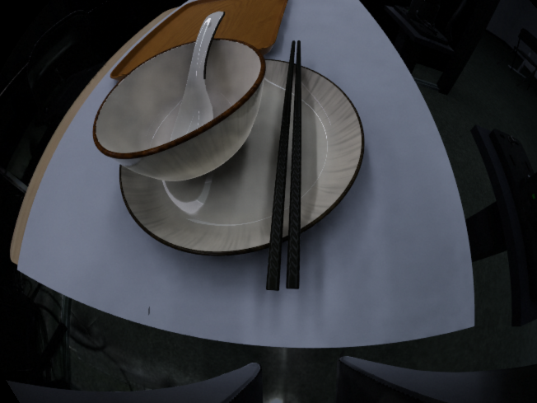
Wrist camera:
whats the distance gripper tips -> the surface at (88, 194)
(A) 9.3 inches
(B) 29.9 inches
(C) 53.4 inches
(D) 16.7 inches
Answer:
A
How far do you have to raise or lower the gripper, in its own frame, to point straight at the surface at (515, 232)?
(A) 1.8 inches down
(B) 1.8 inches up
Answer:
B
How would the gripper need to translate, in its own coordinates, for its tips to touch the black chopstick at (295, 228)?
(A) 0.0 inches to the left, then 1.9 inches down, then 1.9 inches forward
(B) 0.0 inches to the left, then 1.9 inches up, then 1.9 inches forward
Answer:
B
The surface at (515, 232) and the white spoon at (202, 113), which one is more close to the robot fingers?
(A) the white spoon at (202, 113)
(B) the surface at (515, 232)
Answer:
A
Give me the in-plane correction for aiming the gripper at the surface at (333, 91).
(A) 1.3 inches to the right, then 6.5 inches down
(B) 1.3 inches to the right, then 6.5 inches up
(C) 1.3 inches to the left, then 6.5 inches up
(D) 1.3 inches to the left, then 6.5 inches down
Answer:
B
